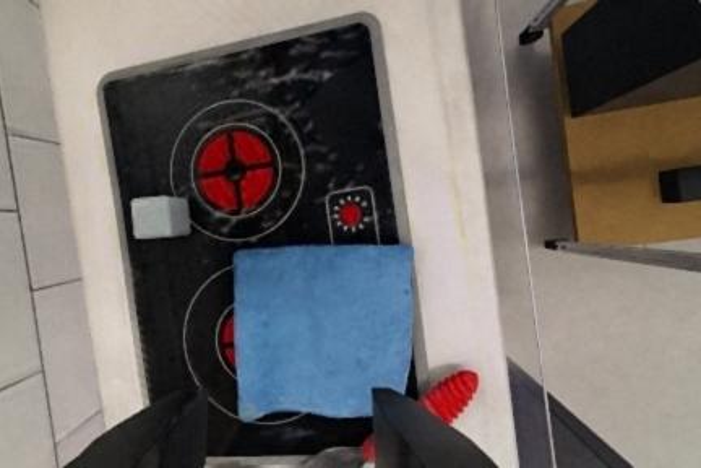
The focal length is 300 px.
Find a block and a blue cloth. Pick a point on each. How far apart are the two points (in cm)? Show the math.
Block: pixel (167, 216), depth ≈ 17.7 cm
Blue cloth: pixel (322, 340), depth ≈ 18.4 cm
Offset across the image ≈ 11.8 cm
Depth offset = 18.4 - 17.7 = 0.7 cm
Straight-line distance = √(offset across the image² + depth offset²) = √(11.8² + 0.7²) = 11.8 cm
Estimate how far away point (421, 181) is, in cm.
18.3
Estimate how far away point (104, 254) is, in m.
0.22
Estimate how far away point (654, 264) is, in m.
0.41
